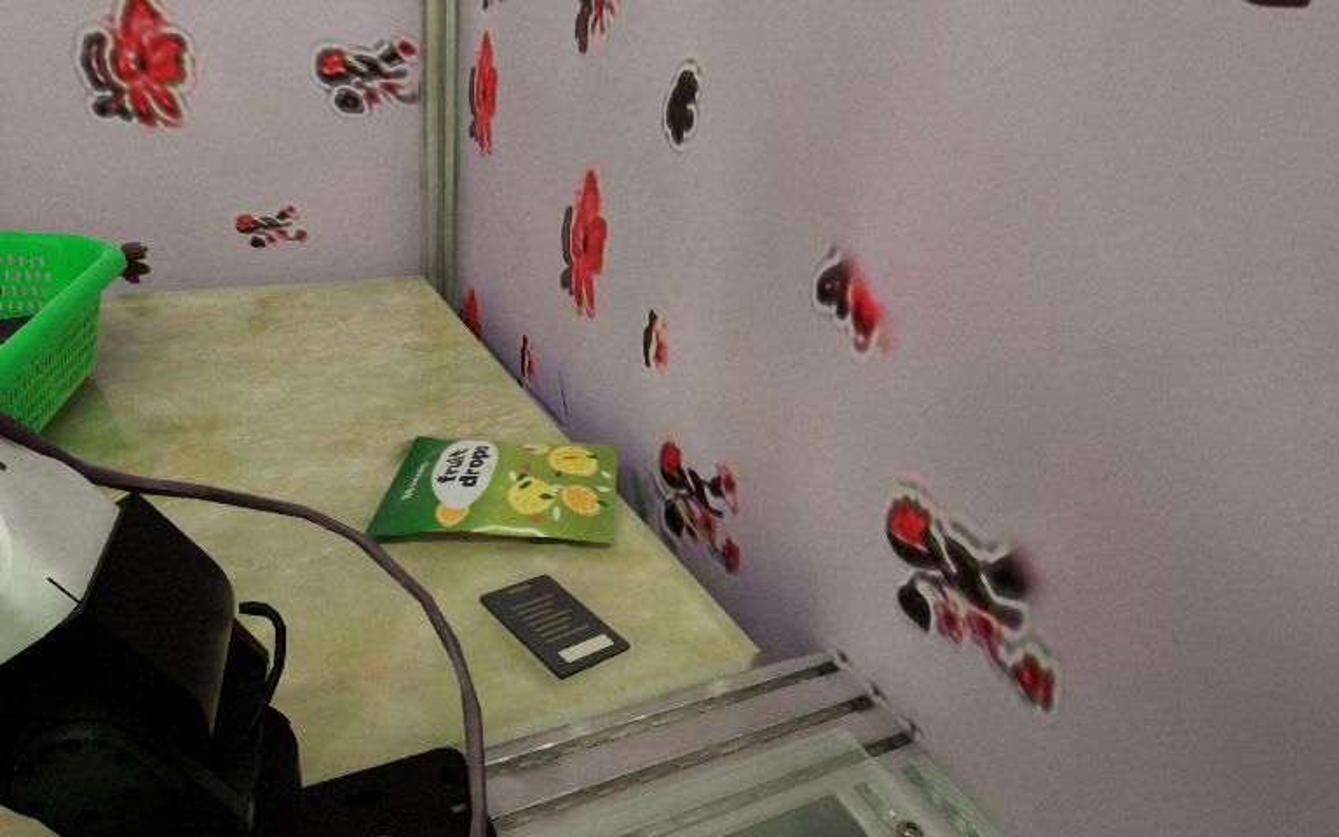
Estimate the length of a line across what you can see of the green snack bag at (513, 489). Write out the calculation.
True span: about 15.3 cm
Edges: (390, 485), (615, 493)
Span in pixels = sqrt((615 - 390)^2 + (493 - 485)^2) = 225 px
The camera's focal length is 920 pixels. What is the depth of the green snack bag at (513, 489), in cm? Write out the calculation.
Depth = focal length * true span / span in pixels = 920 * 15.3 / 225 = 62.6 cm
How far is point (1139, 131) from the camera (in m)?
0.33
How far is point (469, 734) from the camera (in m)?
0.35
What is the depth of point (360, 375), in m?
0.80
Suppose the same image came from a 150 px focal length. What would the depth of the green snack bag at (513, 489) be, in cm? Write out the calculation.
Depth = focal length * true span / span in pixels = 150 * 15.3 / 225 = 10.2 cm
